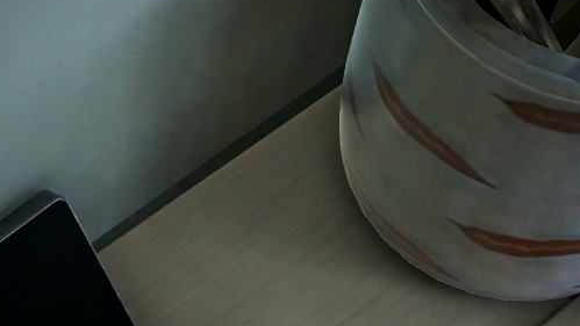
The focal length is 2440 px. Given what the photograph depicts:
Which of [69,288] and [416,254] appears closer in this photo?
[69,288]

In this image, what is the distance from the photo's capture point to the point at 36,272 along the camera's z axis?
32.55 inches

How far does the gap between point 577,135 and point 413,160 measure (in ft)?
0.263

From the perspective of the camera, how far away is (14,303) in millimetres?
824

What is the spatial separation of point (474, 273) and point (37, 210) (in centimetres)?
16.8

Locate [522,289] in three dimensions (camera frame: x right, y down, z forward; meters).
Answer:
(0.086, 0.047, 0.897)

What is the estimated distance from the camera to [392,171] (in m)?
0.869

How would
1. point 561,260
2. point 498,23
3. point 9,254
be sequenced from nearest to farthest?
1. point 498,23
2. point 9,254
3. point 561,260

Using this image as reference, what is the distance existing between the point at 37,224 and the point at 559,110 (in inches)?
7.13

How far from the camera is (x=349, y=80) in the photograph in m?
0.889

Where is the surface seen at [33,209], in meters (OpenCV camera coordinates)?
(-0.087, 0.016, 0.825)

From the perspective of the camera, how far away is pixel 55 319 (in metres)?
0.835

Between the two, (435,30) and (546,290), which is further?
(546,290)

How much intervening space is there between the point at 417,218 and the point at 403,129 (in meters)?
0.047

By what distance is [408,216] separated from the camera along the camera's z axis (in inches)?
34.70

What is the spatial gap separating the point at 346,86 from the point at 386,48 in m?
0.070

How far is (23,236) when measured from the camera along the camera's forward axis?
2.693ft

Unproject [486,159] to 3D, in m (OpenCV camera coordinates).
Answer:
(0.066, -0.001, 0.819)

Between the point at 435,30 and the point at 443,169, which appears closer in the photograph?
the point at 435,30

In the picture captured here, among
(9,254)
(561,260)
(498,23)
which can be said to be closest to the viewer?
(498,23)

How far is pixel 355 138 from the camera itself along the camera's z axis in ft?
2.923

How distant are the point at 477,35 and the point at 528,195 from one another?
0.292 feet

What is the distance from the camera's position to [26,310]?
32.59 inches
